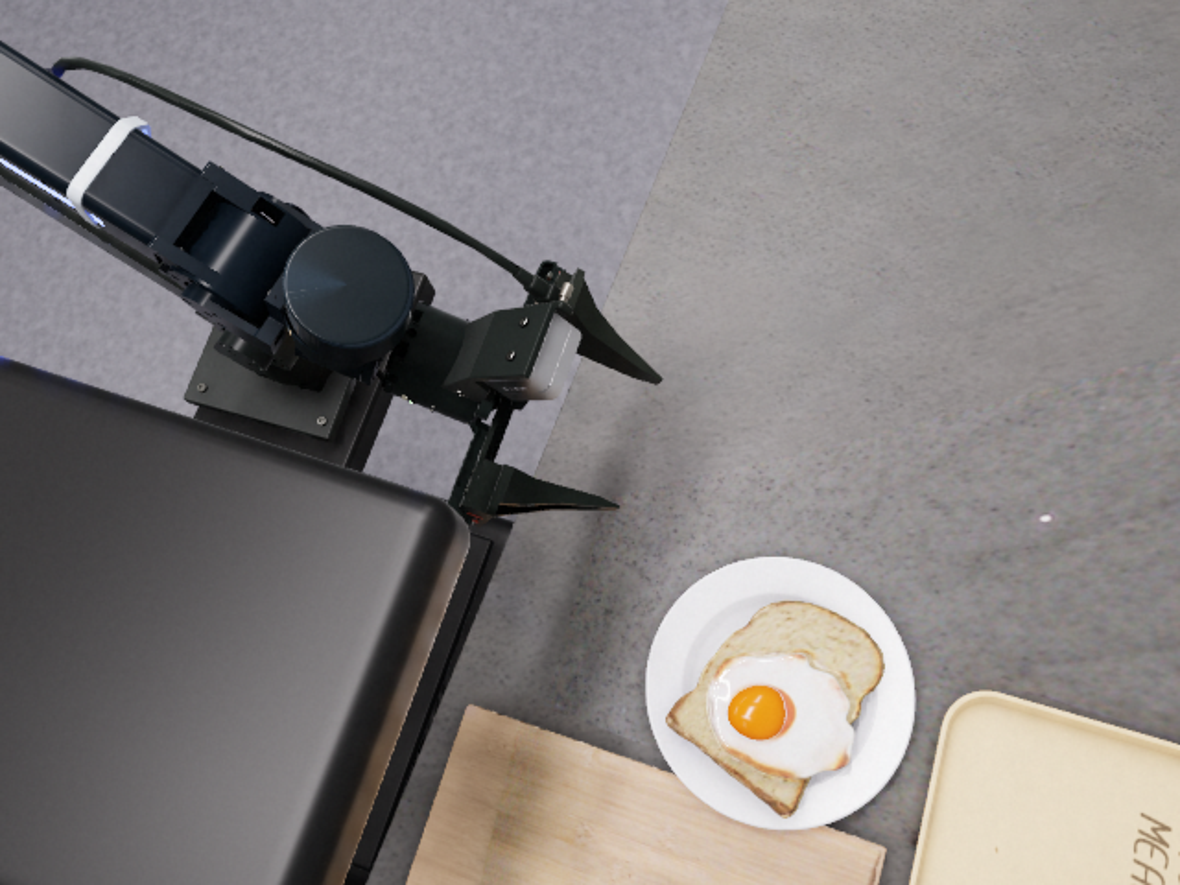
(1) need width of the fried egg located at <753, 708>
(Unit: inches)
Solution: about 4.0 inches
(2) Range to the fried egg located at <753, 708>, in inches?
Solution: about 28.8 inches
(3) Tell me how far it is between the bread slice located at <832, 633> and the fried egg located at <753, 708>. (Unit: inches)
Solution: about 3.5 inches
